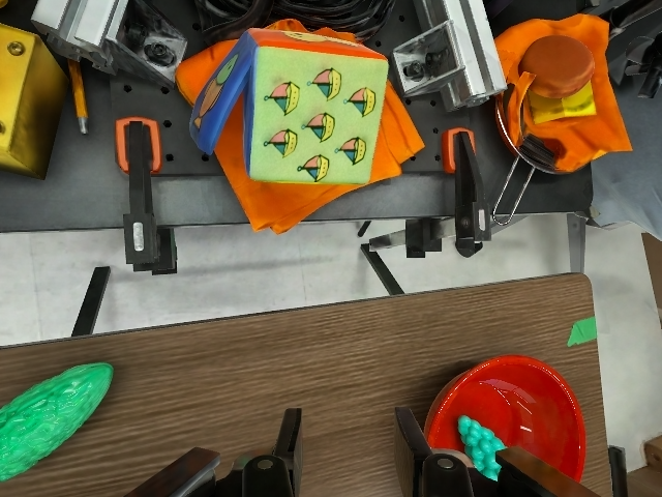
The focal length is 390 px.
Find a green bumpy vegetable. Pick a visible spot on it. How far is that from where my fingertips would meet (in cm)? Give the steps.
Where the fingertips would meet: at (348, 429), depth ≈ 15.3 cm
Green bumpy vegetable: at (86, 384), depth ≈ 25.3 cm
Ahead = object depth − fingertip depth = 25.3 − 15.3 = 10.0 cm
Right of the fingertips ≈ -16.7 cm
Down from the fingertips ≈ 1.7 cm
Distance = √(ahead² + right² + down²) = √(10.0² + (-16.7)² + 1.7²) = 19.5 cm
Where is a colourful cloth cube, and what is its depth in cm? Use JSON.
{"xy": [287, 123], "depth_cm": 21.9}
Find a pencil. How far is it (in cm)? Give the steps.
Pixel: (73, 77)
Opposite edges: (73, 60), (85, 135)
Span in the image = √((85 − 73)² + (135 − 60)²) = 76 px
Real span ≈ 5.4 cm
Depth = focal length × real span ÷ span in the image = 390 × 5.4 ÷ 76 = 27.7 cm
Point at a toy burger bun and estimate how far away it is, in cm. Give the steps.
Pixel: (571, 70)
Opposite edges: (525, 51), (588, 82)
Span in the image = √((588 − 525)² + (82 − 51)²) = 70 px
Real span ≈ 6.2 cm
Depth = focal length × real span ÷ span in the image = 390 × 6.2 ÷ 70 = 34.5 cm
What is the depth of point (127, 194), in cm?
28.9
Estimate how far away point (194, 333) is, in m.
0.303
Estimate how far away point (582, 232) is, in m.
1.133
